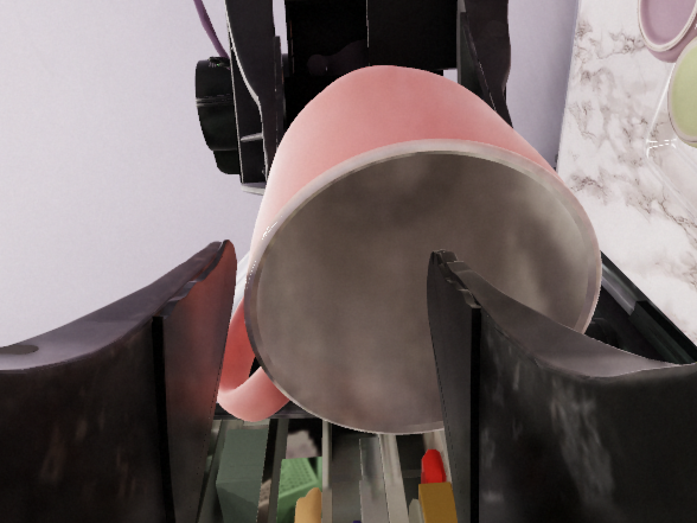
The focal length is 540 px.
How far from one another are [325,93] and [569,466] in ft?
0.387

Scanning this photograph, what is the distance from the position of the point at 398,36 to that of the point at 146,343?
203 mm

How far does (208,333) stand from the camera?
12.3cm

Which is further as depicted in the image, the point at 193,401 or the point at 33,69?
the point at 33,69

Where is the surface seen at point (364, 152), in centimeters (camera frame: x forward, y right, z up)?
(10.3, 0.3, 2.1)

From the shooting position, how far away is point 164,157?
0.783m

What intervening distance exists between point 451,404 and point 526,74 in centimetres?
70.5

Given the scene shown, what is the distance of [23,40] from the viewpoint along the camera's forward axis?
2.342 feet

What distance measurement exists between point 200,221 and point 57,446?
0.791 metres

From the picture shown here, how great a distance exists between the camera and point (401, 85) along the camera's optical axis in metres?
0.136

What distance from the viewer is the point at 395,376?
6.32 inches

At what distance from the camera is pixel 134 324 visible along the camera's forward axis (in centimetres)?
8.8

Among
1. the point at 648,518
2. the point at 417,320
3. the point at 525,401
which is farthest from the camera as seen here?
the point at 417,320

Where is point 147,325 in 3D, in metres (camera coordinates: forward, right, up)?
(0.090, -0.033, -0.011)

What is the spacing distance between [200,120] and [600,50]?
1.587 feet

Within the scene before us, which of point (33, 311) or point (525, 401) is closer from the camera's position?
point (525, 401)

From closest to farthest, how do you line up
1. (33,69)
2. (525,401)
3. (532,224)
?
(525,401) < (532,224) < (33,69)

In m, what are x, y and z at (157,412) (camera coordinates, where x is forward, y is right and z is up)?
(0.097, -0.034, -0.027)

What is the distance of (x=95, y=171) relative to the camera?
792 millimetres

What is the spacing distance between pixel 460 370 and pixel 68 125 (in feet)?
2.625

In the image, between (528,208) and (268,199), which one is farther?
(528,208)

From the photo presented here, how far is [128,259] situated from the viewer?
33.68 inches

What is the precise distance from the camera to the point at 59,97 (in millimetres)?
746
